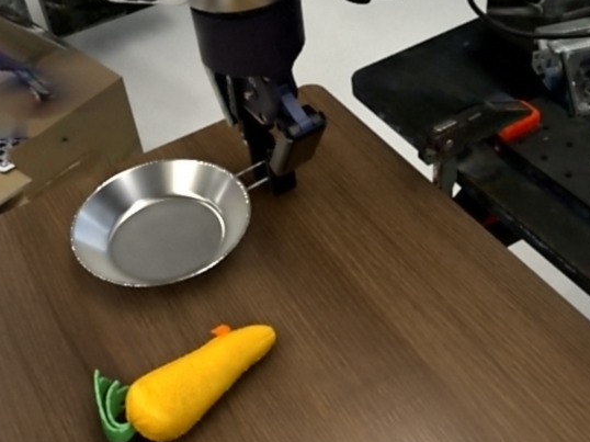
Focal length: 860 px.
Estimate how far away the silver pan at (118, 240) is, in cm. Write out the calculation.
Real size ≈ 13.6 cm
Edges: (73, 222), (248, 222)
Size in pixels = 248 - 73 = 175 px
Depth = focal length * real size / size in pixels = 860 * 13.6 / 175 = 66.8 cm
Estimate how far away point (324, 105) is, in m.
0.769
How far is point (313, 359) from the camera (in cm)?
56.5
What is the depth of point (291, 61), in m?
0.582
